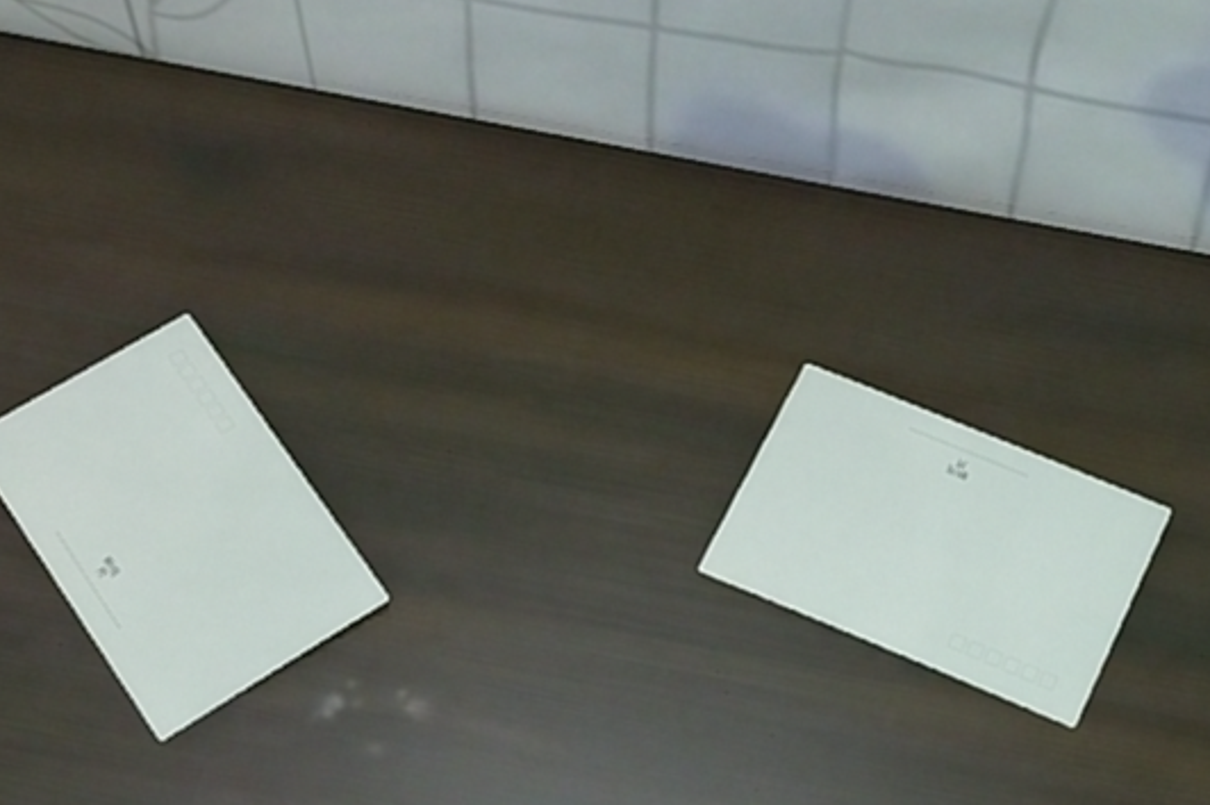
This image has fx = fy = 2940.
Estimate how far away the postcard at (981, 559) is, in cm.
104.6
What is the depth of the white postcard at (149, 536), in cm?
102.8
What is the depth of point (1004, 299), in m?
1.09
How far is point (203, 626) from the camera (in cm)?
102.4
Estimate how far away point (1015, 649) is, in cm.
102.0
